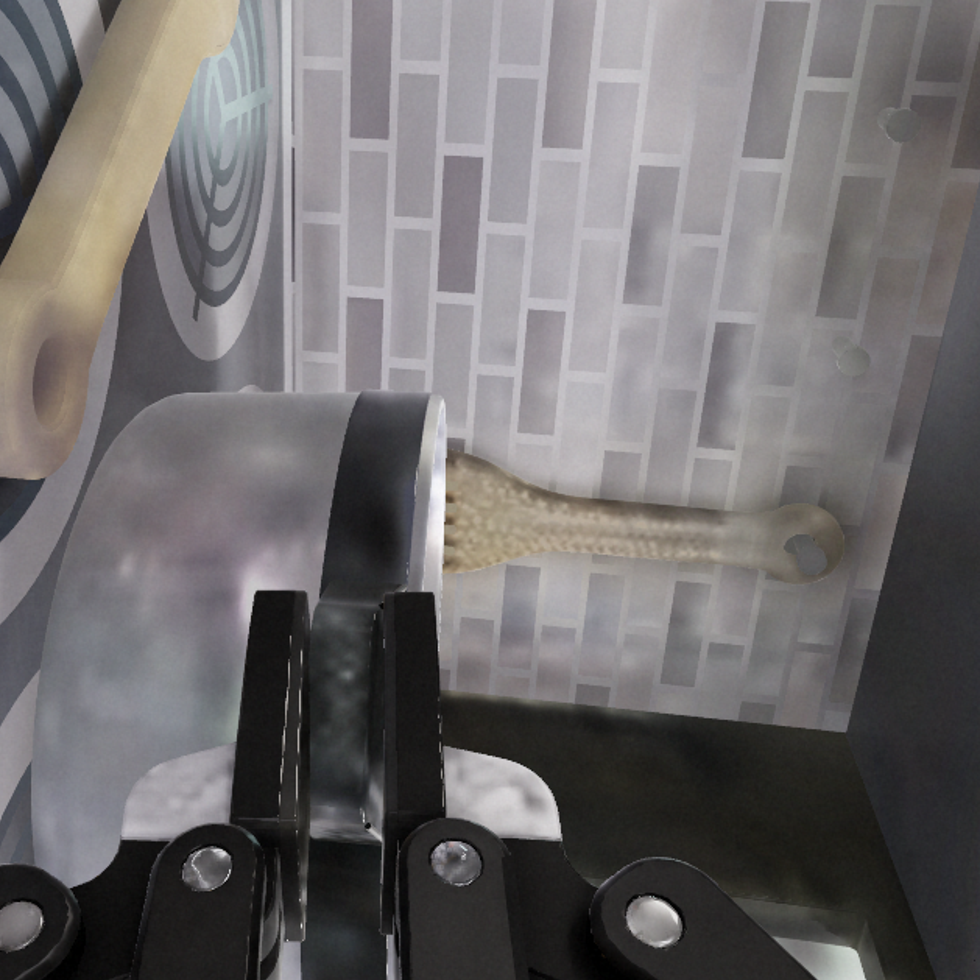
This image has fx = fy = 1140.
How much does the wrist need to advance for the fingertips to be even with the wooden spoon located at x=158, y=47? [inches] 3.2
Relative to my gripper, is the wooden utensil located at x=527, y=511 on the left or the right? right
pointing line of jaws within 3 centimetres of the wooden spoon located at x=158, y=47 No
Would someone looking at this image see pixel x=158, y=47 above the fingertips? Yes
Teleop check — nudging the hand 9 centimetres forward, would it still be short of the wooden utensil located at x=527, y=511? Yes
